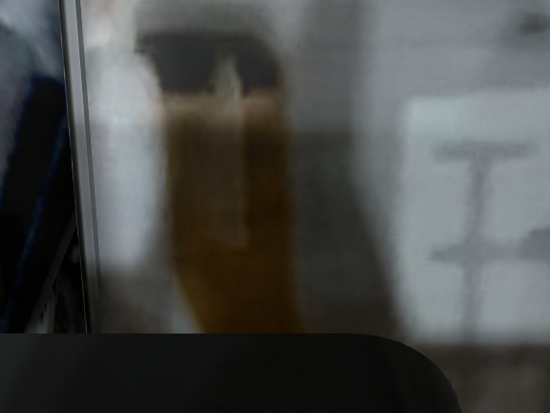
estimated depth of pixel 460,314 = 12.8 cm
depth at pixel 254,223 = 12.0 cm
pixel 268,54 depth value = 11.1 cm
range pixel 119,56 to pixel 254,223 = 3.0 cm
straight-line distance pixel 460,314 to pixel 242,240 = 3.5 cm
